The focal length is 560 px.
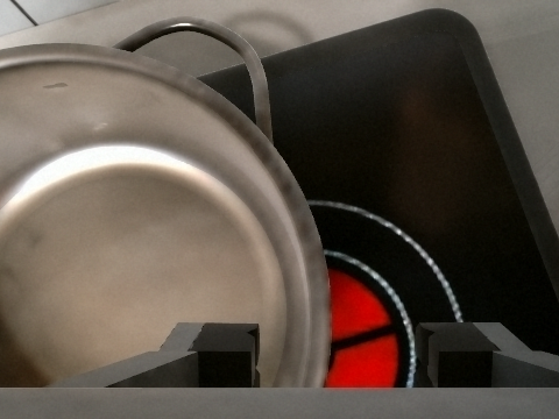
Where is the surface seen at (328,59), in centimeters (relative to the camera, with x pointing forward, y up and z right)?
(17.7, 4.8, 1.6)

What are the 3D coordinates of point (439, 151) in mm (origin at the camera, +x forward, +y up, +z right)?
(169, 18, 49)

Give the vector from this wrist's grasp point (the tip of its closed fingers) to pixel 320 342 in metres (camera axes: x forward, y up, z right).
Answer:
(0.006, 0.002, -0.003)

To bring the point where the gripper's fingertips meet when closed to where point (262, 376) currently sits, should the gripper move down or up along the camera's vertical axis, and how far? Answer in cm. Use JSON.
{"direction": "down", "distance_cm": 1.9}

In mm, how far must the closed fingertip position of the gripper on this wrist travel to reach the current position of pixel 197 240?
75

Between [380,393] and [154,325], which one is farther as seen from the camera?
[154,325]

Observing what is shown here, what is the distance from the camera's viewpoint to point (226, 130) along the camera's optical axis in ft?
0.412

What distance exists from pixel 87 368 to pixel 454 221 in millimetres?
116

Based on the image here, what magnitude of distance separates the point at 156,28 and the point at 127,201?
0.057 metres

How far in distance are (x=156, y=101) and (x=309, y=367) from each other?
74 millimetres

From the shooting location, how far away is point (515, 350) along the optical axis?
8.3cm

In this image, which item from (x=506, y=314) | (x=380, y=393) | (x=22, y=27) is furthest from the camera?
(x=22, y=27)

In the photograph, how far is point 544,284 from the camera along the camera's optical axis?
0.525ft

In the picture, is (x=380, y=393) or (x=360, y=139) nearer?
(x=380, y=393)

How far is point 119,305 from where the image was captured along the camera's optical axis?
16.5 cm

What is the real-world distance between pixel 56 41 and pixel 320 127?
0.306 ft

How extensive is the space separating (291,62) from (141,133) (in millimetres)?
52

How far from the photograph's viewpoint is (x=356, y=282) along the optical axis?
0.536 feet

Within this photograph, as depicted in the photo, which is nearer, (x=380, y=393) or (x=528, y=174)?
(x=380, y=393)

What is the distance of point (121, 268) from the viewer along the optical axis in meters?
0.167

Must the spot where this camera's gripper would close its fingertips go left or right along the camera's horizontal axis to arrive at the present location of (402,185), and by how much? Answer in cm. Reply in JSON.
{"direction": "right", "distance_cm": 2.7}

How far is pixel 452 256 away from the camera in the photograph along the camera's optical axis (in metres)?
0.163

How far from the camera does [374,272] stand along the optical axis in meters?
0.164

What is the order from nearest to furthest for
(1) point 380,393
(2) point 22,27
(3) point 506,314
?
(1) point 380,393 < (3) point 506,314 < (2) point 22,27

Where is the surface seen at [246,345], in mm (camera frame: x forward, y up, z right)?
(88, -21, -5)

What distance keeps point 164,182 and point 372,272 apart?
0.069m

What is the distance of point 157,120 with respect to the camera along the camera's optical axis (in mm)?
155
